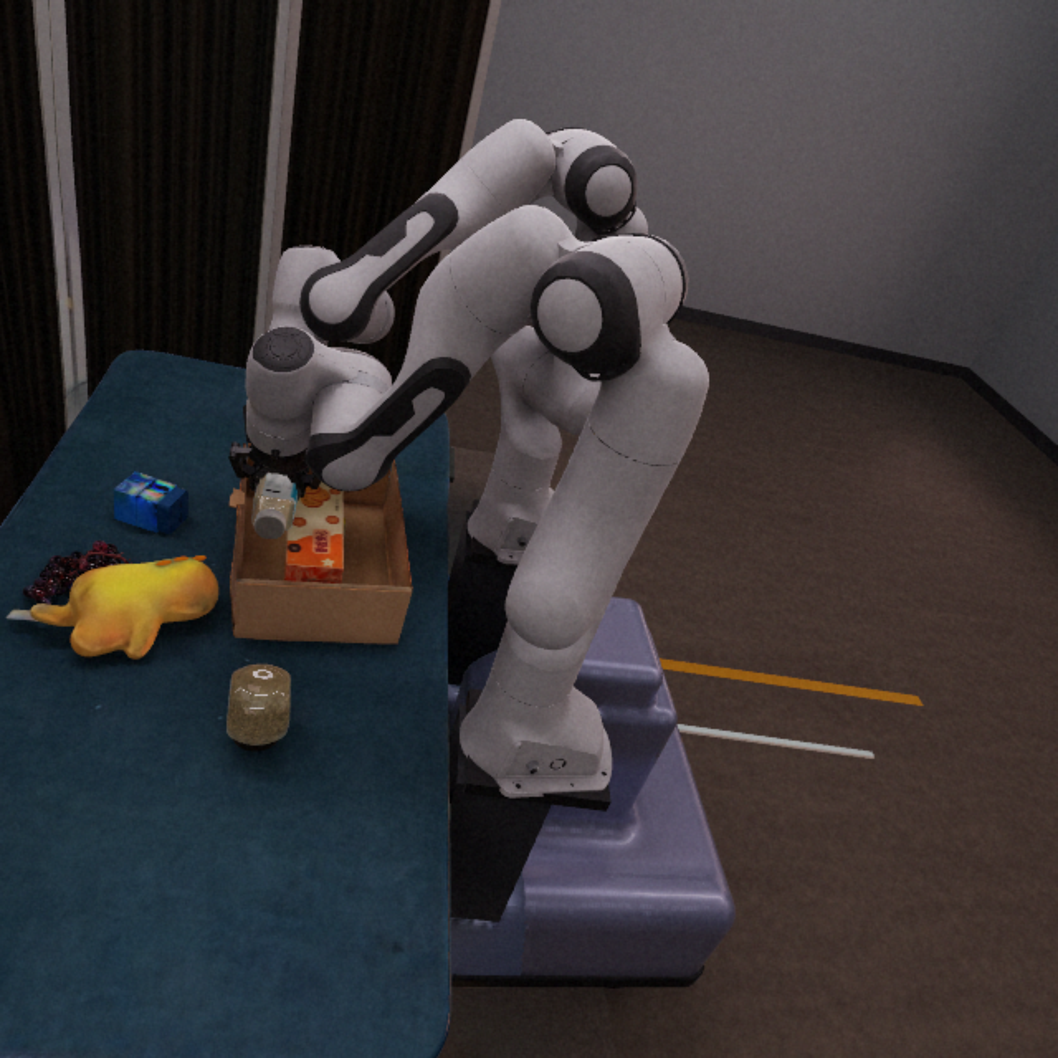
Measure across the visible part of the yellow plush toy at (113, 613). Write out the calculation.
Real span ≈ 11.8 cm
Edges: (108, 565), (118, 649)
Span in the image = √((118 − 108)² + (649 − 565)²) = 85 px
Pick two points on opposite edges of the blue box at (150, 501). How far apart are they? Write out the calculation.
Real span ≈ 8.4 cm
Edges: (142, 528), (158, 479)
Span in the image = √((158 − 142)² + (528 − 479)²) = 52 px
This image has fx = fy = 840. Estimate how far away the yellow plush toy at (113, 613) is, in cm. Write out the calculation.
Depth = focal length × real span ÷ span in the image = 840 × 11.8 ÷ 85 = 116.6 cm
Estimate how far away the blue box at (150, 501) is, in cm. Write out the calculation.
Depth = focal length × real span ÷ span in the image = 840 × 8.4 ÷ 52 = 135.7 cm
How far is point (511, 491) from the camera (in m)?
1.491
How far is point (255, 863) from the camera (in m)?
0.986
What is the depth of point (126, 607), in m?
1.150
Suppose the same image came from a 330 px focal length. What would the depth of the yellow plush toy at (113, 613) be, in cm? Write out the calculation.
Depth = focal length × real span ÷ span in the image = 330 × 11.8 ÷ 85 = 45.8 cm
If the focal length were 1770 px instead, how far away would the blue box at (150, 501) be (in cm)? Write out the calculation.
Depth = focal length × real span ÷ span in the image = 1770 × 8.4 ÷ 52 = 285.9 cm
